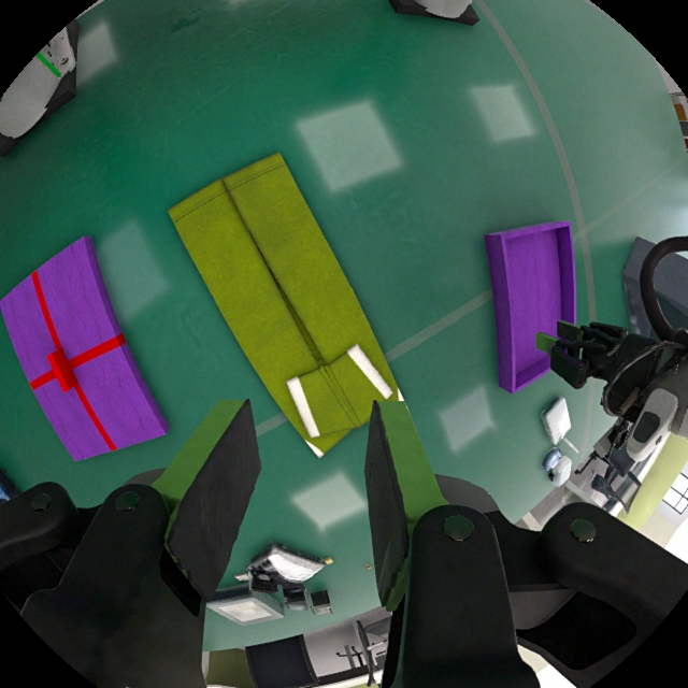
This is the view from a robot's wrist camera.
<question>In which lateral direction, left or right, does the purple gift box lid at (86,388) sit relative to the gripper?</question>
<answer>Left.</answer>
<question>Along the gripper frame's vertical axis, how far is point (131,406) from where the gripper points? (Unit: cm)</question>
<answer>Down by 12.1 cm.</answer>
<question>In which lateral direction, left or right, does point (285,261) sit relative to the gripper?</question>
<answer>Left.</answer>
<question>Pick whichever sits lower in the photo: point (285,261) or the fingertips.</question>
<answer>The fingertips.</answer>
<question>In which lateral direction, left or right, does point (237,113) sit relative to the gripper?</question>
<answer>Left.</answer>
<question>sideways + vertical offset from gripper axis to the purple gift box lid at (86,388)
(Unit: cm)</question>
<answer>Left by 35.1 cm; down by 9.1 cm.</answer>
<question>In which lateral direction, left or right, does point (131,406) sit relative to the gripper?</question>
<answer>Left.</answer>
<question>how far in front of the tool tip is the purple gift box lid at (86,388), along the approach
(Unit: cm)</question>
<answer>19.7 cm.</answer>
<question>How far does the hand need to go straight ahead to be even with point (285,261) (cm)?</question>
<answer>27.4 cm.</answer>
